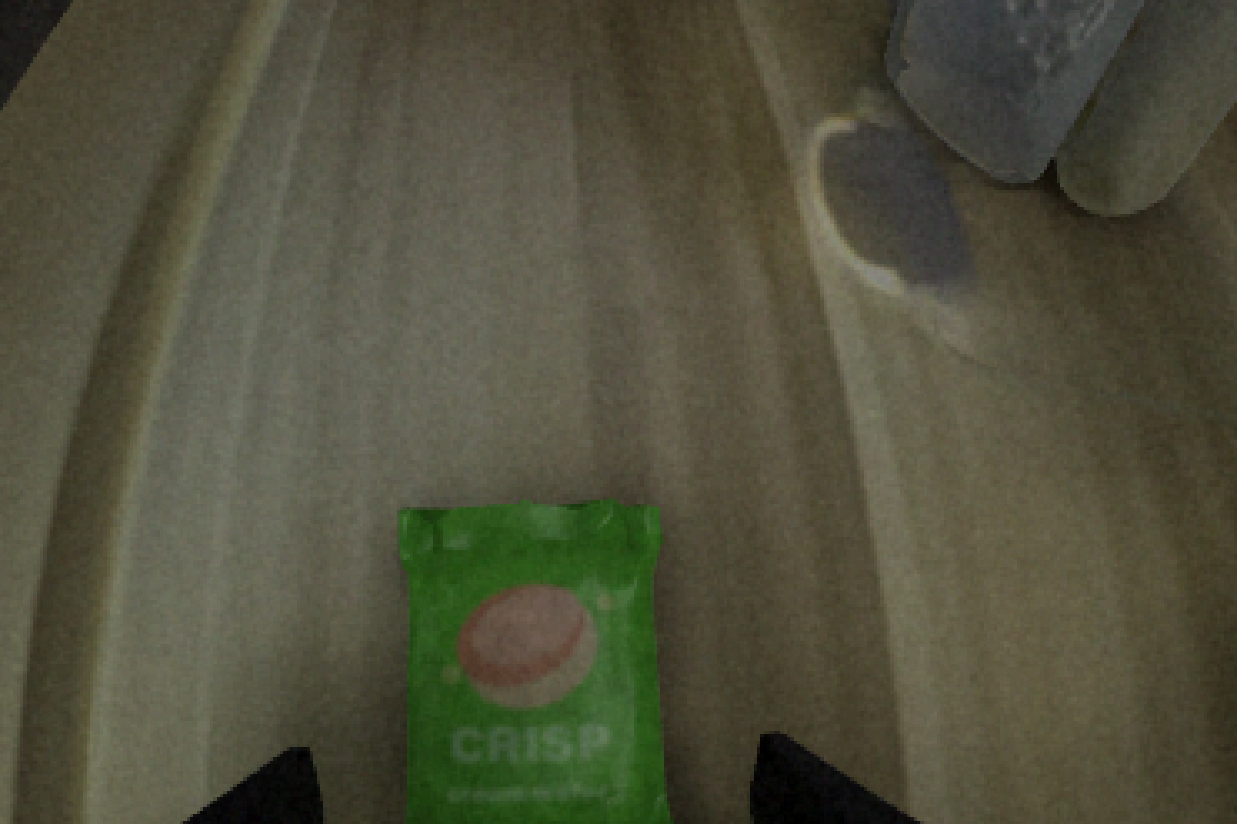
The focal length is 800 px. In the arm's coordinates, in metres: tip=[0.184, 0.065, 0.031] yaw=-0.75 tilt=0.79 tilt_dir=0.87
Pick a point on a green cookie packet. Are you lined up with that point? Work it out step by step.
Green cookie packet: pixel (518, 658)
Where the gripper would land, going straight down: (540, 782)
Gap right in the picture ≈ -0.003 m
Gap up in the picture ≈ 0.023 m
Picture right, in the arm's axes = (cos(yaw), sin(yaw)) = (cos(-0.75), sin(-0.75)) = (0.732, -0.682)
Picture up, in the arm's axes = (-sin(yaw), cos(yaw)) = (0.682, 0.732)
Move = gap right · picture right + gap up · picture up = -0.003 · (0.732, -0.682) + 0.023 · (0.682, 0.732) = (0.013, 0.019) m
New position = tip + move = (0.184, 0.065) + (0.013, 0.019) = (0.197, 0.084) m
Length of the move = √(0.013² + 0.019²) = 0.023 m
Lined up (within 0.02 m)? 0.023 ≥ 0.02, so no
